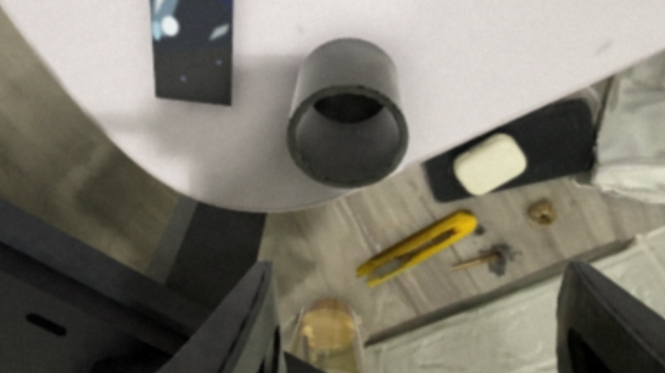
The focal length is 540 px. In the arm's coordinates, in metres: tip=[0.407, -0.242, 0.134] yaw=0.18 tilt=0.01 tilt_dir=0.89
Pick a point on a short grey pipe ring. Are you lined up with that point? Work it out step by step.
Short grey pipe ring: pixel (365, 151)
Where the gripper would land: (397, 151)
Gap right in the image ≈ -0.009 m
Gap up in the image ≈ -0.010 m
Image right, in the arm's axes = (cos(yaw), sin(yaw)) = (cos(0.18), sin(0.18)) = (0.984, 0.179)
Image up, in the arm's axes = (-sin(yaw), cos(yaw)) = (-0.179, 0.984)
Move = gap right × image right + gap up × image up = -0.009 × (0.984, 0.179) + (-0.010) × (-0.179, 0.984) = (-0.007, -0.011) m
Goal = tip + move = (0.407, -0.242) + (-0.007, -0.011) = (0.400, -0.253) m
Distance to move = √((-0.007)² + (-0.011)²) = 0.013 m
Lined up (within 0.02 m)? 0.013 < 0.02, so yes
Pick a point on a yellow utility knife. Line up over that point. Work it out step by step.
Yellow utility knife: pixel (456, 231)
Where the gripper would land: (397, 151)
Gap right in the image ≈ 0.087 m
Gap up in the image ≈ -0.268 m
Image right, in the arm's axes = (cos(yaw), sin(yaw)) = (cos(0.18), sin(0.18)) = (0.984, 0.179)
Image up, in the arm's axes = (-sin(yaw), cos(yaw)) = (-0.179, 0.984)
Move = gap right × image right + gap up × image up = 0.087 × (0.984, 0.179) + (-0.268) × (-0.179, 0.984) = (0.134, -0.248) m
Goal = tip + move = (0.407, -0.242) + (0.134, -0.248) = (0.541, -0.490) m
Distance to move = √(0.134² + (-0.248)²) = 0.282 m
Lined up before moving (within 0.02 m)? 0.282 ≥ 0.02, so no
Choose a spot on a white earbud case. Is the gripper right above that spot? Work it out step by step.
White earbud case: pixel (497, 158)
Where the gripper would land: (397, 151)
Gap right in the image ≈ 0.112 m
Gap up in the image ≈ -0.173 m
Image right, in the arm's axes = (cos(yaw), sin(yaw)) = (cos(0.18), sin(0.18)) = (0.984, 0.179)
Image up, in the arm's axes = (-sin(yaw), cos(yaw)) = (-0.179, 0.984)
Move = gap right × image right + gap up × image up = 0.112 × (0.984, 0.179) + (-0.173) × (-0.179, 0.984) = (0.141, -0.150) m
Goal = tip + move = (0.407, -0.242) + (0.141, -0.150) = (0.548, -0.392) m
Distance to move = √(0.141² + (-0.150)²) = 0.206 m
Lined up (within 0.02 m)? 0.206 ≥ 0.02, so no
